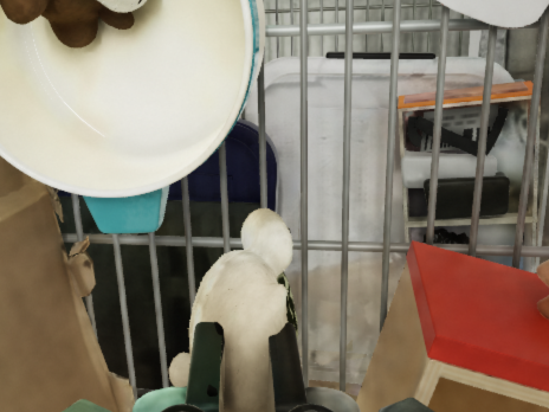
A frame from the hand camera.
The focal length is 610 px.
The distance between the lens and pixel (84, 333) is 32.8 centimeters.
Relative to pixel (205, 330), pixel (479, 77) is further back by 51.5 centimeters.
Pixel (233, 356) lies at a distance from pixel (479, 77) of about 59.1 centimeters.
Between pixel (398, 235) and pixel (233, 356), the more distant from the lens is pixel (398, 235).
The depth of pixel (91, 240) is 32.4 centimeters.
